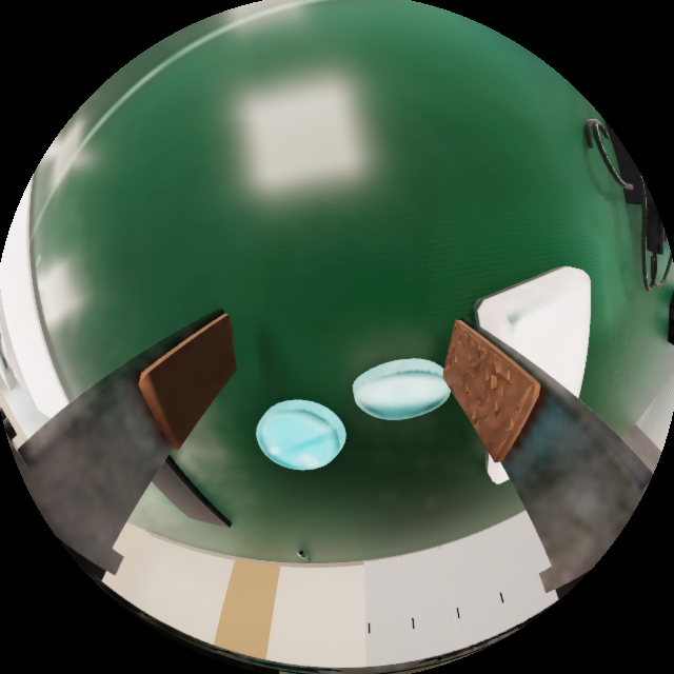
> If I'm looking through this camera, how far away is the point at column 226, row 356? A rough figure will do.
roughly 8 cm
> which is nearer, the point at column 334, row 445 or the point at column 563, row 334
the point at column 563, row 334
> Looking at this photo, what's the depth of the point at column 296, row 405? A rough figure will do.
roughly 13 cm
> Estimate the distance between the camera and the point at column 509, row 335. A rough figure will do.
roughly 9 cm
> Work out how far the point at column 212, row 512 is from the camera's viewpoint. A rough figure will do.
roughly 19 cm
